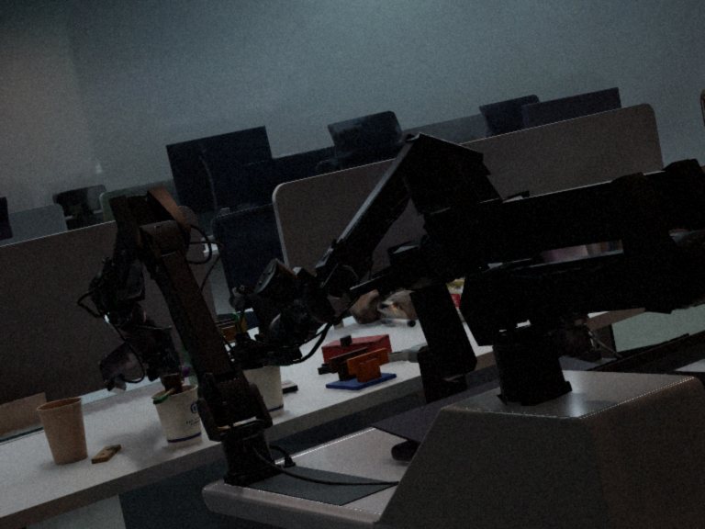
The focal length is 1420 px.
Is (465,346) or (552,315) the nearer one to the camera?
(552,315)

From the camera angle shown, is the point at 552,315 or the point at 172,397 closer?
the point at 552,315

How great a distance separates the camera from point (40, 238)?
108.32 inches

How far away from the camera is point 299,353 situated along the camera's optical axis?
2195 mm

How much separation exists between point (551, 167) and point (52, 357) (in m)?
1.379

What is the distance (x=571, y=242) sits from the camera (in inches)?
49.77

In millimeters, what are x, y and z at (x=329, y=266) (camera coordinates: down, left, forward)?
(3, 34, 2080)

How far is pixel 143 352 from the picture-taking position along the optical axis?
2.315 meters

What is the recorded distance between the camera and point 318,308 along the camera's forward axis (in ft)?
6.826

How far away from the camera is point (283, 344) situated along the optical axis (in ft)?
6.951

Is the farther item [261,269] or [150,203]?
[261,269]

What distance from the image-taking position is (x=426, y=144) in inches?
83.03

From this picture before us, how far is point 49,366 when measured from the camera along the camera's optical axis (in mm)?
2755

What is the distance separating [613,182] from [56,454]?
1.335 meters

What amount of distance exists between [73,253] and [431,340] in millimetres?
1431

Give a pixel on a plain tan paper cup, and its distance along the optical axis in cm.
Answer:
[56,423], 223.7 cm

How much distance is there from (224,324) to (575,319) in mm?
621

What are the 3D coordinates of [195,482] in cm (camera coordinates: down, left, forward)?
(46.8, 33.6, 305.0)
